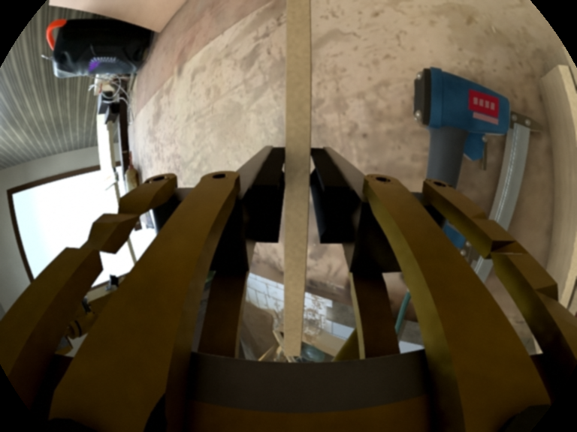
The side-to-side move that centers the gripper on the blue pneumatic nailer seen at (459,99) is 0.14 metres to the right.
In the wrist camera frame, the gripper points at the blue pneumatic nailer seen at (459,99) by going up.
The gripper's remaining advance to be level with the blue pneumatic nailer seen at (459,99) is 0.04 metres.
